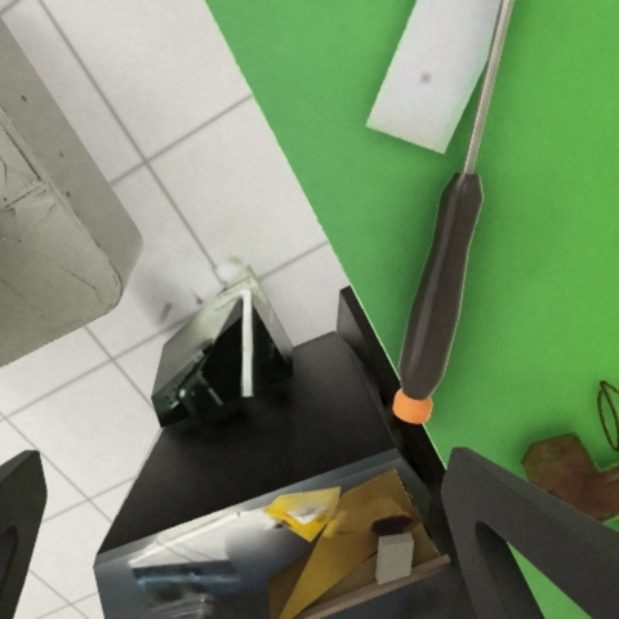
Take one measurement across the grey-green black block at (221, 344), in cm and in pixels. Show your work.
Real size ~ 25.2 cm
Endpoints: (156, 378), (277, 317)
Size in pixels = sqrt((277 - 156)**2 + (378 - 317)**2) = 136 px
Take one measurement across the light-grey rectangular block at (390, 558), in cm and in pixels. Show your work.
Real size ~ 3.3 cm
Endpoints: (378, 557), (411, 560)
Size in pixels = sqrt((411 - 378)**2 + (560 - 557)**2) = 33 px
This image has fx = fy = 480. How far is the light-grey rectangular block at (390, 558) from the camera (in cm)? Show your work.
Depth = focal length * real size / size in pixels = 480 * 3.3 / 33 = 48.0 cm
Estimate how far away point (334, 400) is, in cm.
67.7
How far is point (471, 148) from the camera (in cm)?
12.3
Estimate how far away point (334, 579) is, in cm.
48.6
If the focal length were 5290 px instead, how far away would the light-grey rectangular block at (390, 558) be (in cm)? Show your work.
Depth = focal length * real size / size in pixels = 5290 * 3.3 / 33 = 529.0 cm
